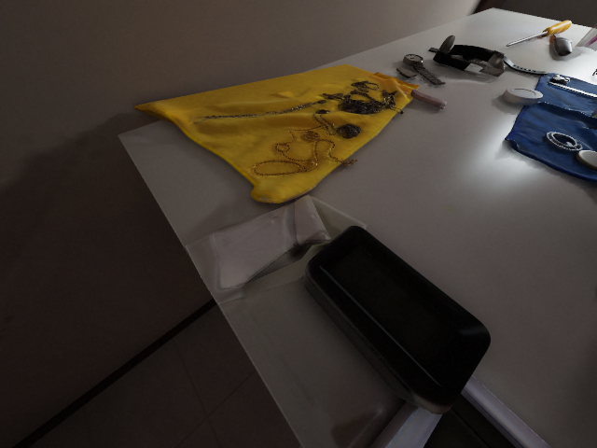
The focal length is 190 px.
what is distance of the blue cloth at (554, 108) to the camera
The distance between the camera and the blue cloth at (554, 108) comes out to 29.2 centimeters.
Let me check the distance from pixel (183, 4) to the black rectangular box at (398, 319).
The vector from pixel (183, 4) to the black rectangular box at (398, 319) has a length of 41.1 centimeters.
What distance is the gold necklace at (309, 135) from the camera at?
The gold necklace at (309, 135) sits 23.5 centimeters from the camera.
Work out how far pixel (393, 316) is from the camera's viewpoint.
From the viewpoint of this photo, pixel (393, 316) is 11.2 centimeters away.
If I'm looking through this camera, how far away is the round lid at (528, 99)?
From the lens, the round lid at (528, 99) is about 29.2 centimeters away.
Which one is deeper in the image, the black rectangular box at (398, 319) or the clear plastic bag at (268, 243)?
For the clear plastic bag at (268, 243) versus the black rectangular box at (398, 319), the deeper object is the clear plastic bag.
